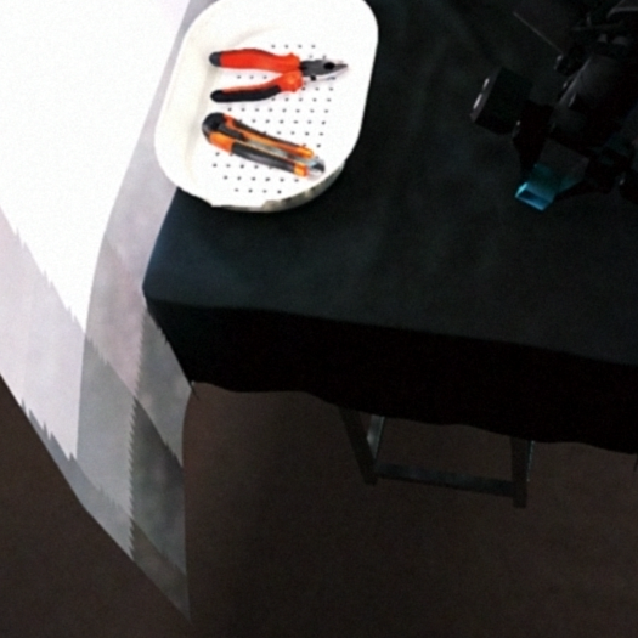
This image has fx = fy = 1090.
More than 200 centimetres between the camera and the orange pliers at (241,58)? Return a boolean.
false

Estimate the distance between the camera and the cyan block at (542,190). Give it in cm. Answer in a sentence.
In camera coordinates, the cyan block at (542,190) has a depth of 105.0 centimetres.

Can you measure the orange pliers at (241,58) to the utility knife at (214,123) (cm)? Answer in a sentence.
Measured point to point, the orange pliers at (241,58) and the utility knife at (214,123) are 8.9 centimetres apart.

Length of the straight line joining the spot at (328,144) and the cyan block at (542,190) (cm)? Answer in a sentence.
A straight line from the spot at (328,144) to the cyan block at (542,190) would be 25.1 centimetres long.

For this image, determine the depth of the utility knife at (214,123). Give it in cm. Answer in a sentence.
The depth at the utility knife at (214,123) is 120.1 centimetres.

What depth does the camera see the spot at (473,385) at (cm)? Answer in a sentence.
In camera coordinates, the spot at (473,385) has a depth of 111.3 centimetres.

What's the as-the-crow-flies distance from the spot at (461,363) to the spot at (362,16) (cm)? Answer in a sentence.
The Euclidean distance from the spot at (461,363) to the spot at (362,16) measures 41.1 centimetres.

